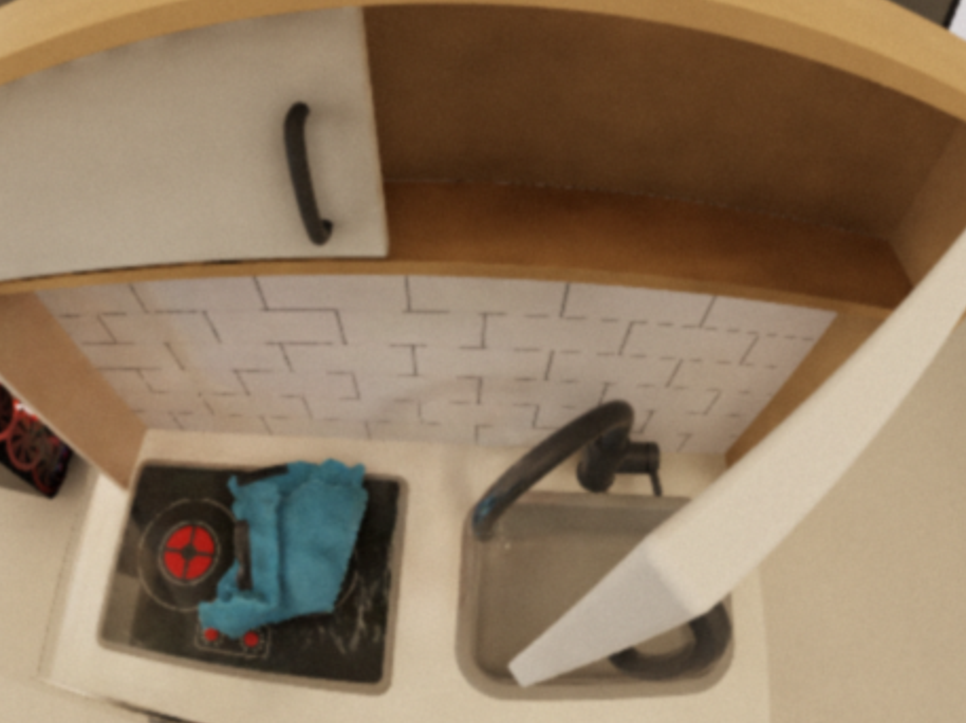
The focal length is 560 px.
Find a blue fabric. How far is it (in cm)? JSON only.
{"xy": [301, 525], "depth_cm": 44.4}
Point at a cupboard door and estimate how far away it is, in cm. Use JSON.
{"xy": [671, 561], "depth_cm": 4.4}
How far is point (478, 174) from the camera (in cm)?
26.4
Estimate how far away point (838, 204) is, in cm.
24.1
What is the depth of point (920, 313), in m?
0.06
